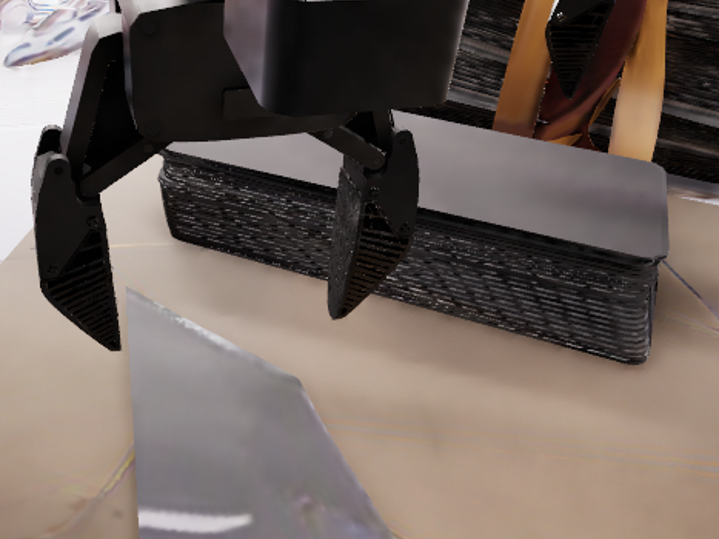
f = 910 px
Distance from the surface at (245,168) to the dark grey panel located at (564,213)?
18.0cm
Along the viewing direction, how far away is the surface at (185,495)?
38.4cm
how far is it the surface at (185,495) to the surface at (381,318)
16.4cm
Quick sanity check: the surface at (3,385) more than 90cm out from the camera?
no
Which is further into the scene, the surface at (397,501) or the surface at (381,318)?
the surface at (381,318)
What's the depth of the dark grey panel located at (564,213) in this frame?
51.0cm
